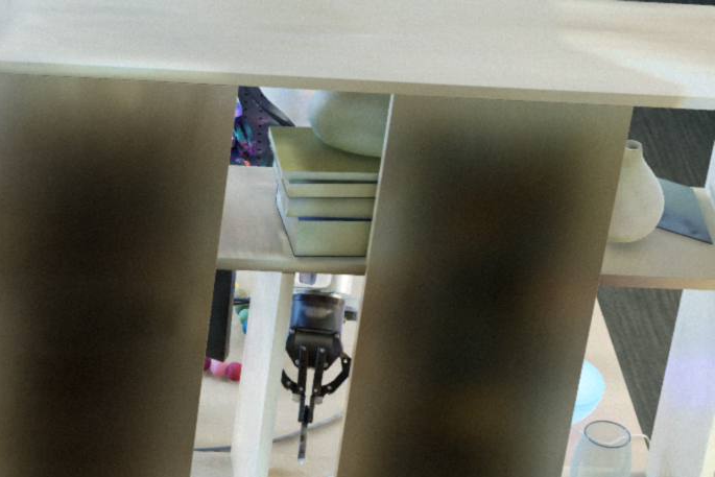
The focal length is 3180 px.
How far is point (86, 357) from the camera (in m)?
4.024
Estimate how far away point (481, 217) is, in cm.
397.1
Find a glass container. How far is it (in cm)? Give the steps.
Location: (592, 464)
Edges: (570, 463), (631, 463)
Apparent size = 631 - 570 = 61 px
Actual size ≈ 8.3 cm
Distance = focal length · actual size / apparent size = 3180 · 8.3 / 61 = 432.7 cm
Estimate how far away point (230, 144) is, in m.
3.873
